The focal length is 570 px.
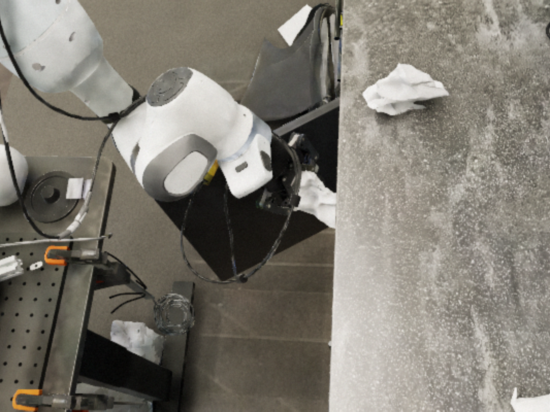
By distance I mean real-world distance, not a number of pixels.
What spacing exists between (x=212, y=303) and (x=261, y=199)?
0.892 m

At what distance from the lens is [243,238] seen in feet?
4.875

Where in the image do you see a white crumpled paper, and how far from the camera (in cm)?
[397,91], 88.6 cm

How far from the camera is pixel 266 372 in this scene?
163.9cm

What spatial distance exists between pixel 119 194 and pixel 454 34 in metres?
1.298

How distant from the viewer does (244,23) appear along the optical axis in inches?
85.46

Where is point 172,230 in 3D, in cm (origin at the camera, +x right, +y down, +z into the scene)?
(-33.2, 7.9, 185.9)

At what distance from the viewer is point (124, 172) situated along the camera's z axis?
1.972 meters

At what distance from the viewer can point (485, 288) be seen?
0.800m

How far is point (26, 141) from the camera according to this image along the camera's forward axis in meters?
2.079

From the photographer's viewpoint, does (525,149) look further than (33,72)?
Yes

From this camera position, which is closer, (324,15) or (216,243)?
(216,243)

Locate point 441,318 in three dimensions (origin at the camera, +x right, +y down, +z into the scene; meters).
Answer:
(0.230, 0.156, 0.793)

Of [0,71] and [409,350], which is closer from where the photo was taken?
[409,350]

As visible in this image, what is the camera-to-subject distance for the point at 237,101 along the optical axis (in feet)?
6.616

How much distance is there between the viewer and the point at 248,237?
1495 millimetres

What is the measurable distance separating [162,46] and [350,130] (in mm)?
1442

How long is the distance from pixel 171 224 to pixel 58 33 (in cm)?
129.7
